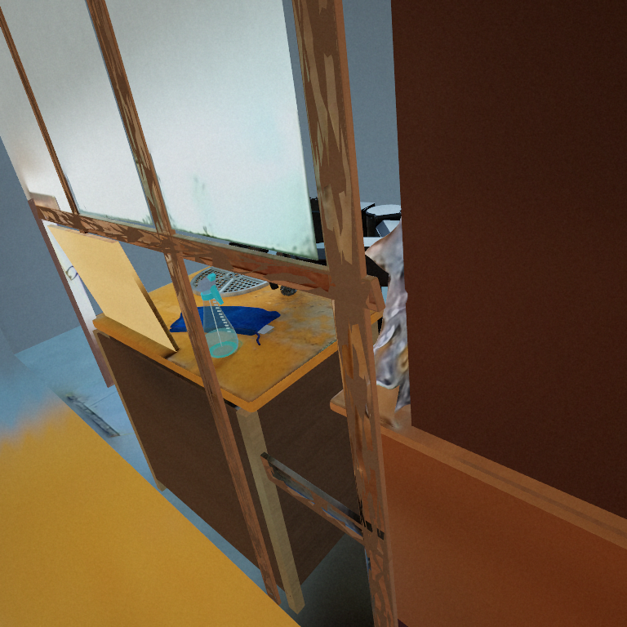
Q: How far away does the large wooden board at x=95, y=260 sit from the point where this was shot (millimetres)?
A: 1051
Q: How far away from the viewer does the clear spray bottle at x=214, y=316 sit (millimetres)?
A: 977
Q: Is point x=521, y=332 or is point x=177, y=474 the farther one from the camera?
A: point x=177, y=474
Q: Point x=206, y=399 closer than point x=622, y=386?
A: nope
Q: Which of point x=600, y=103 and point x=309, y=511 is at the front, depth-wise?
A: point x=600, y=103
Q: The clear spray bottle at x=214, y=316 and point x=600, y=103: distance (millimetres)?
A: 793
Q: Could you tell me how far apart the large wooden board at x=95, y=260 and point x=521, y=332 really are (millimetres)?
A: 954
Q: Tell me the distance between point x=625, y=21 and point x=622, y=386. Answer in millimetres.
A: 298
